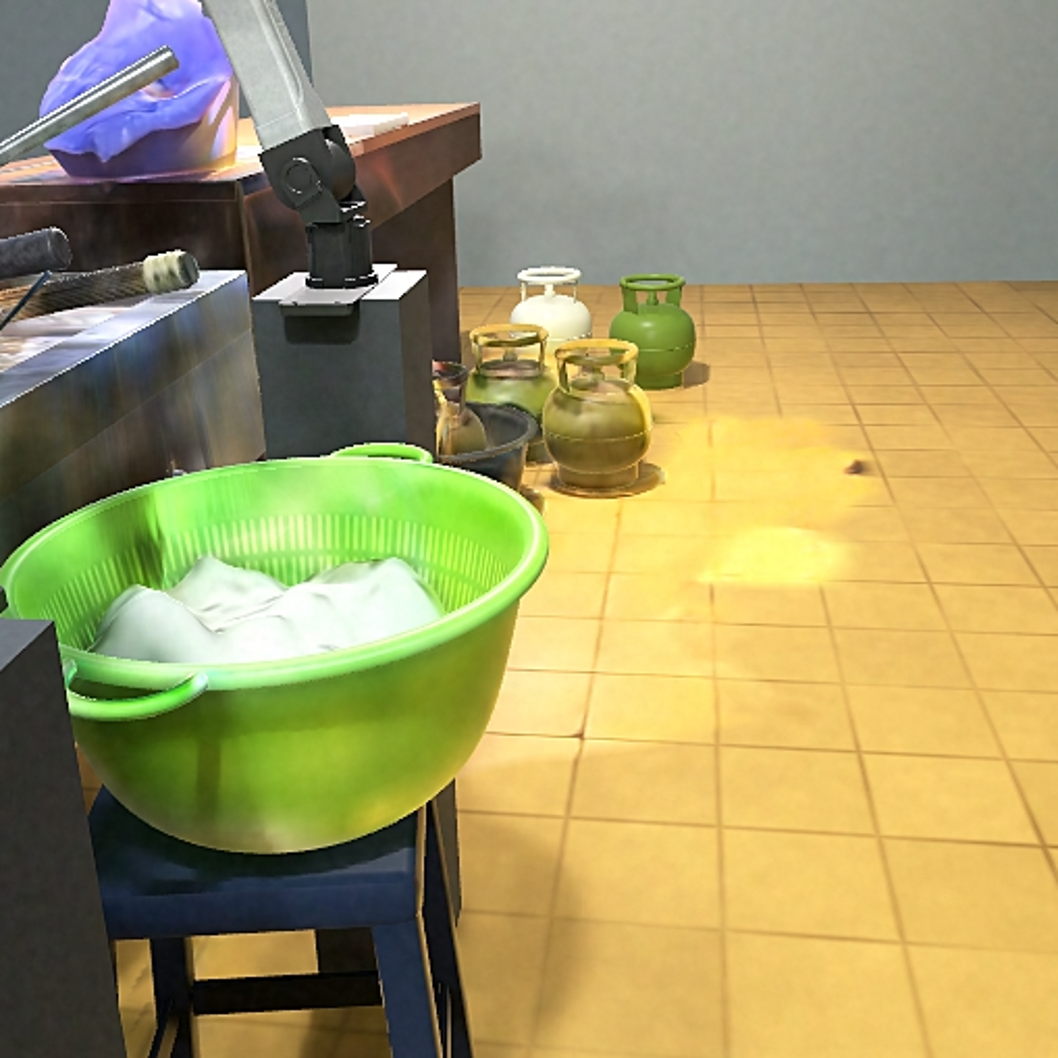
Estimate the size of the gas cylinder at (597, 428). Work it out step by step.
True size ~ 36.7 cm
Edges: (597, 338), (597, 490)
Apparent size = 490 - 338 = 152 px
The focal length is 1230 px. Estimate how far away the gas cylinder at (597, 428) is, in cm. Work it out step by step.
Distance from the camera = focal length * true size / apparent size = 1230 * 36.7 / 152 = 297.0 cm
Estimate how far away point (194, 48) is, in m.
1.759
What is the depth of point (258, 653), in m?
0.896
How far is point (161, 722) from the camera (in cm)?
70.3
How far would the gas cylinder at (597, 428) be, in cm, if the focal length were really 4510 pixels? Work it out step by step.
Distance from the camera = focal length * true size / apparent size = 4510 * 36.7 / 152 = 1088.9 cm
